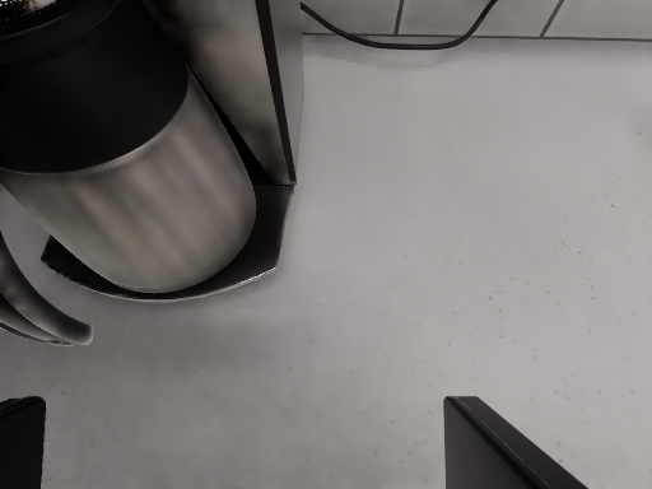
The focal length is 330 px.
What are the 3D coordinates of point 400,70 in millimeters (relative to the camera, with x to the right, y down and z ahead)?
(97, -225, 425)

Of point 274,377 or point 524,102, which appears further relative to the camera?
point 524,102

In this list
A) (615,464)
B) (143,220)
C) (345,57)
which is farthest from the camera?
(345,57)

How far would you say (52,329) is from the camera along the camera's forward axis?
16.0 centimetres

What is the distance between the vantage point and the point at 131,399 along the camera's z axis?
24.6cm

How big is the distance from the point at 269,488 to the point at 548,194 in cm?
36.2

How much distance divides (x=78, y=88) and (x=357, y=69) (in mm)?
357

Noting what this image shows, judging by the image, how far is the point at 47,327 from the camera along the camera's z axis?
0.515ft

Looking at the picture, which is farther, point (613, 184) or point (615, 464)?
point (613, 184)

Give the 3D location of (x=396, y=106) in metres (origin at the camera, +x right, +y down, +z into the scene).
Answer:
(0.085, -0.166, 0.394)

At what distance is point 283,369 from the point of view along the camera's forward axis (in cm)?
25.7

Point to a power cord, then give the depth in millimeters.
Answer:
[396, 47], 392 millimeters

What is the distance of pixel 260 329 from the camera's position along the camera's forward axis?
0.889 feet

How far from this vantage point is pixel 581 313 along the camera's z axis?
27.9cm

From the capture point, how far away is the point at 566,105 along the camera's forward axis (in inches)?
15.67

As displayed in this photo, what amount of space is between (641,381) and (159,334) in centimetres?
38.3

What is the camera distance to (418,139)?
0.370 m

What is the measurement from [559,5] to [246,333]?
0.549 meters
